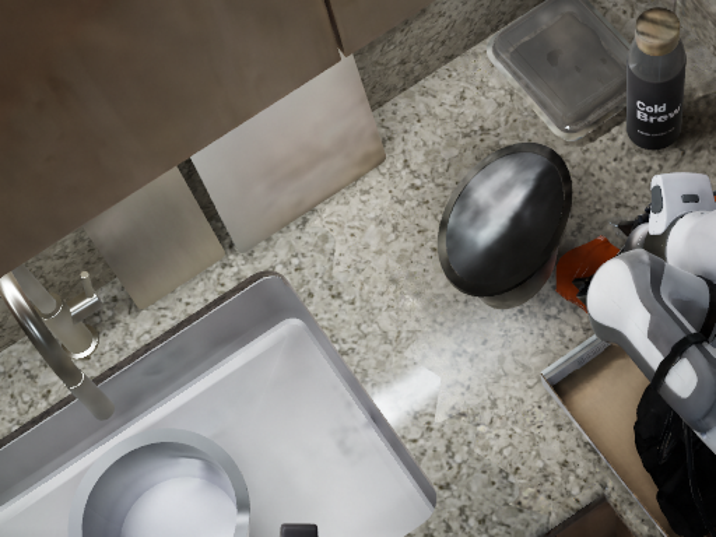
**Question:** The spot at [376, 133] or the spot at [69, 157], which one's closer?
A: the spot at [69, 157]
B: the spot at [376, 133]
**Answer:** A: the spot at [69, 157]

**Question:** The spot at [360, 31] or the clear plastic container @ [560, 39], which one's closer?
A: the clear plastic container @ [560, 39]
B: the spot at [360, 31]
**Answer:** B: the spot at [360, 31]

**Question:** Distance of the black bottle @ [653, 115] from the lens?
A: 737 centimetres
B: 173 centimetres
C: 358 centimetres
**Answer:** B: 173 centimetres

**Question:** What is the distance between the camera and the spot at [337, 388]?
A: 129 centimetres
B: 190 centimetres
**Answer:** B: 190 centimetres

